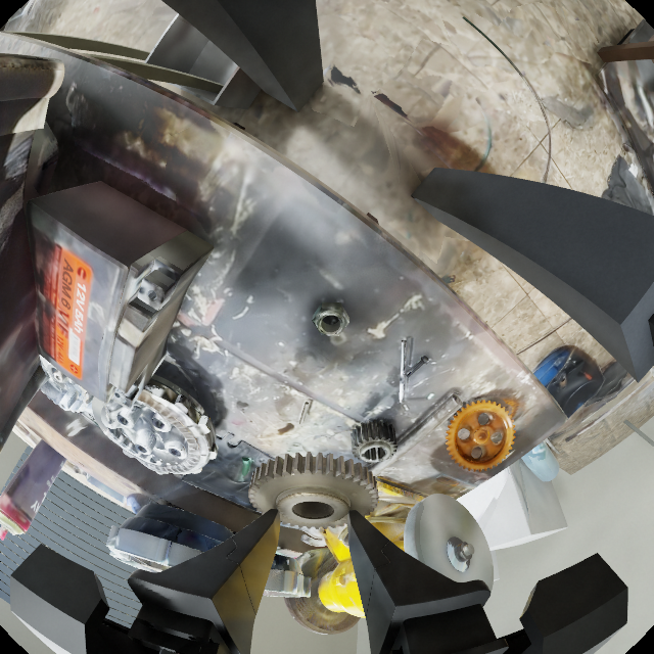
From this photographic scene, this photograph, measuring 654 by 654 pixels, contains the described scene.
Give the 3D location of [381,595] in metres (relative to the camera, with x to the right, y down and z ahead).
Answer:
(0.016, 0.078, 0.064)

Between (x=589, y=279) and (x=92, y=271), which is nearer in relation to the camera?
(x=92, y=271)

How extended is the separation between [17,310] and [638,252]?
0.502 metres

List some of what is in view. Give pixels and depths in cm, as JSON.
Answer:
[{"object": "orange label battery", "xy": [144, 275], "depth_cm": 12.2}, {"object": "steel rod", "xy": [414, 435], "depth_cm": 23.9}, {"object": "toothed gear", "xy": [326, 495], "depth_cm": 11.4}, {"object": "silver hexagon nut", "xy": [317, 318], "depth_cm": 18.5}, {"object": "orange gear", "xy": [466, 414], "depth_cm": 22.6}]

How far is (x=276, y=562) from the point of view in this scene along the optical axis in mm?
240

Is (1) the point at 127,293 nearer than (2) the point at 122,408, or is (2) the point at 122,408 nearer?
(1) the point at 127,293

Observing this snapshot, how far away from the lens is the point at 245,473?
0.896 ft

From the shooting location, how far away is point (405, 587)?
0.060 metres

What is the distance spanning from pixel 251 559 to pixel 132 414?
183mm

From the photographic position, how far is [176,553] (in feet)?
0.628

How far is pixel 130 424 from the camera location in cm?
20.5

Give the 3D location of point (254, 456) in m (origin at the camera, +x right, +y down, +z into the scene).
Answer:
(-0.068, 0.122, 0.265)

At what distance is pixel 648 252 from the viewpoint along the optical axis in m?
0.182

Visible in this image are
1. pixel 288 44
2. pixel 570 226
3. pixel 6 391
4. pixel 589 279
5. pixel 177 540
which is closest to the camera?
pixel 6 391

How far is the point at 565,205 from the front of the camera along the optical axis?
322 millimetres

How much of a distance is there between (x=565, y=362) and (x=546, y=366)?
11.6cm

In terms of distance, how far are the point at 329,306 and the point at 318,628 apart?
37.8 centimetres

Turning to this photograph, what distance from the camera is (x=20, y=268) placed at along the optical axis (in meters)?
0.095
